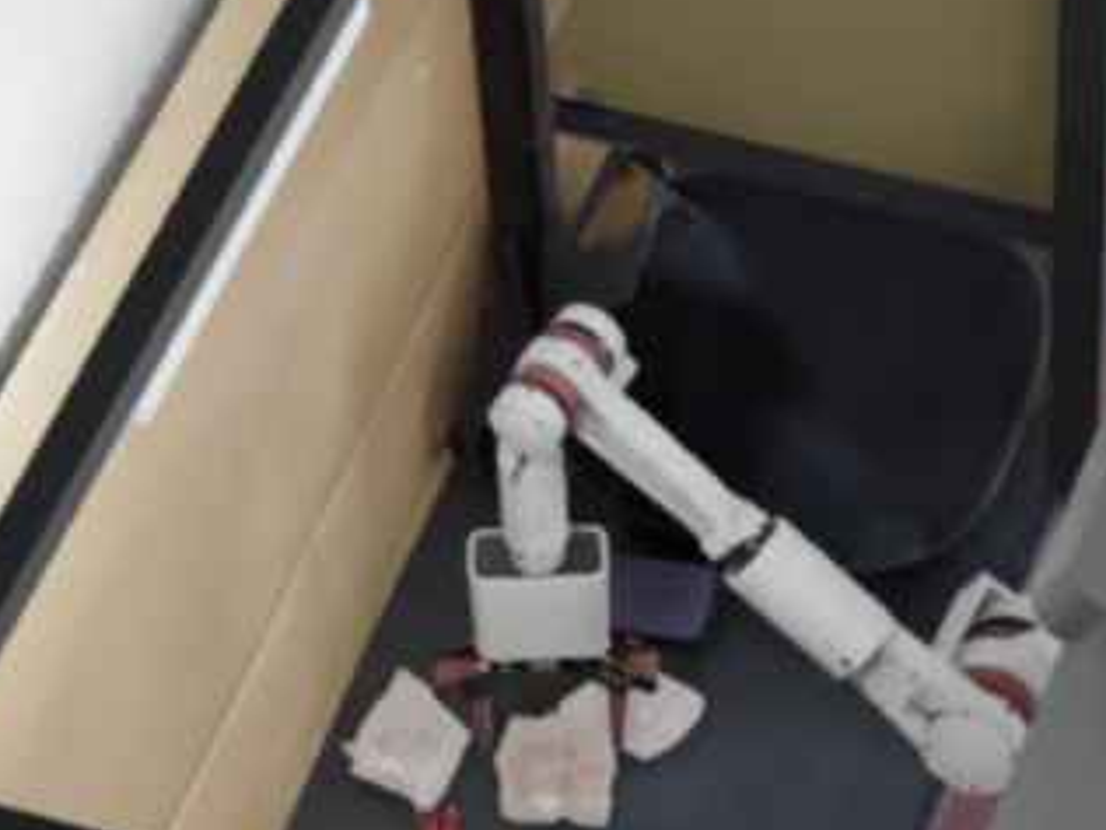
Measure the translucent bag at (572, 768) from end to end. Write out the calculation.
Real size ≈ 7.9 cm
Endpoints: (497, 764), (615, 771)
Size in the image = √((615 - 497)² + (771 - 764)²) = 118 px
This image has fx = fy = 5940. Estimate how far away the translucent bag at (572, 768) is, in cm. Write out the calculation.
Depth = focal length × real size / size in the image = 5940 × 7.9 / 118 = 397.7 cm
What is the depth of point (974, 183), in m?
3.938
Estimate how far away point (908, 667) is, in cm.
367.1
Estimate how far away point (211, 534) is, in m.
3.622
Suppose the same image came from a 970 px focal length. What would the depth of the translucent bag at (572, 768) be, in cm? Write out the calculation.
Depth = focal length × real size / size in the image = 970 × 7.9 / 118 = 64.9 cm
